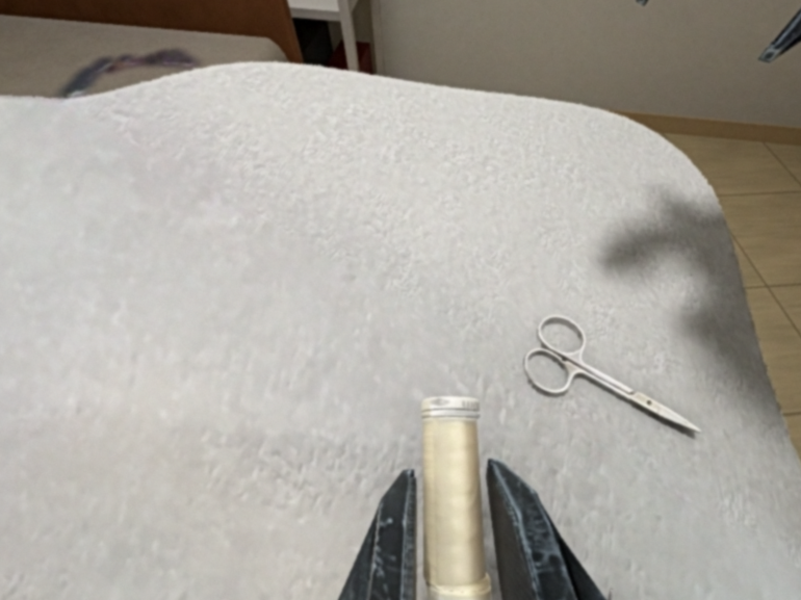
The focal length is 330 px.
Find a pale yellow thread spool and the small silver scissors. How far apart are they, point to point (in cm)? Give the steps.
Pale yellow thread spool: pixel (448, 589), depth: about 8.0 cm
Small silver scissors: pixel (652, 403), depth: about 15.3 cm
Difference in the image plane: about 10.4 cm
Depth difference = 15.3 - 8.0 = 7.3 cm
Distance = sqrt(difference in the image plane^2 + depth difference^2) = sqrt(10.4^2 + 7.3^2) = 12.7 cm
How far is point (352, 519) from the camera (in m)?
0.14
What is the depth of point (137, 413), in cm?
15.2
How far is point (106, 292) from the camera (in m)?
0.17
